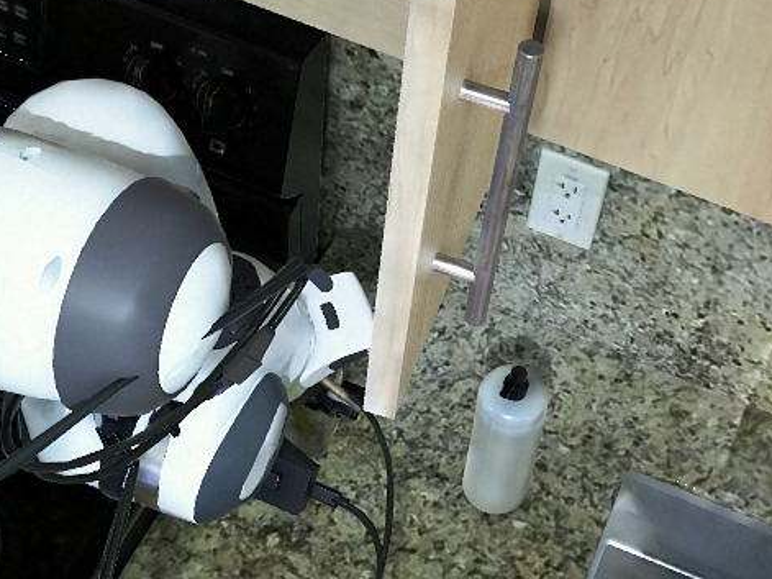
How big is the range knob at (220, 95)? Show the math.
True span ≈ 5.1 cm
Edges: (217, 77), (227, 130)
Apparent span = √((227 - 217)² + (130 - 77)²) = 54 px
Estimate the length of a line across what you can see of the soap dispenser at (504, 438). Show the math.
True span ≈ 6.3 cm
Edges: (472, 432), (538, 446)
Apparent span = √((538 - 472)² + (446 - 432)²) = 67 px
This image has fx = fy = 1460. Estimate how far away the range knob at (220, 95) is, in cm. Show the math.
Distance = focal length · true span / apparent span = 1460 · 5.1 / 54 = 137.9 cm
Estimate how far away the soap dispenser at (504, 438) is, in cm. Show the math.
Distance = focal length · true span / apparent span = 1460 · 6.3 / 67 = 137.3 cm
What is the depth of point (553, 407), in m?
1.525
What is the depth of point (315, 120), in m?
1.429
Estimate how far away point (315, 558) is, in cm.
137.8
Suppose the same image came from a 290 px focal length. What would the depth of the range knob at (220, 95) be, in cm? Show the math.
Distance = focal length · true span / apparent span = 290 · 5.1 / 54 = 27.4 cm
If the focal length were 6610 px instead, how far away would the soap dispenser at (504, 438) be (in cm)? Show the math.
Distance = focal length · true span / apparent span = 6610 · 6.3 / 67 = 621.5 cm
